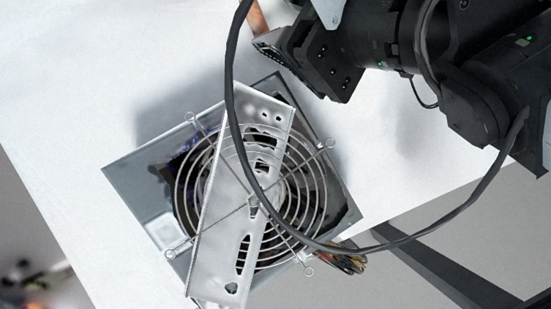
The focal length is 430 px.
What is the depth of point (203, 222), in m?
0.326
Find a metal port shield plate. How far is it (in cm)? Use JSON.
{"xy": [216, 244], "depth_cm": 33.2}
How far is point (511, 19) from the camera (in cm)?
23.7
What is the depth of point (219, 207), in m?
0.330
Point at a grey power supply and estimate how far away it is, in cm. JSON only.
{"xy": [182, 160], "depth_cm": 33.7}
